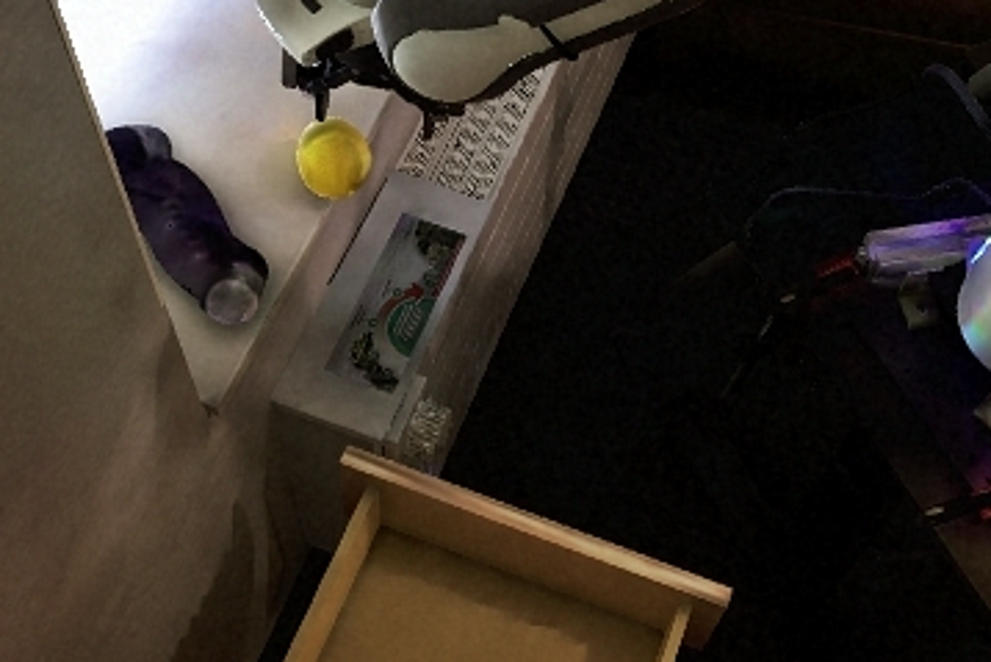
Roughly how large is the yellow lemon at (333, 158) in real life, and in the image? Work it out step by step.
True span ≈ 7.4 cm
Edge pixels: (333, 119), (333, 198)
Apparent span = 198 - 119 = 79 px
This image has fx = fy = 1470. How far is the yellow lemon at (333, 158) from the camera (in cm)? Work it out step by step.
Depth = focal length × true span / apparent span = 1470 × 7.4 / 79 = 137.7 cm
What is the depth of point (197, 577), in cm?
143.8
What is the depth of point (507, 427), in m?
2.13
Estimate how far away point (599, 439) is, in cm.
214.2
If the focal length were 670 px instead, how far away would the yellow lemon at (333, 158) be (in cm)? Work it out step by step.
Depth = focal length × true span / apparent span = 670 × 7.4 / 79 = 62.8 cm
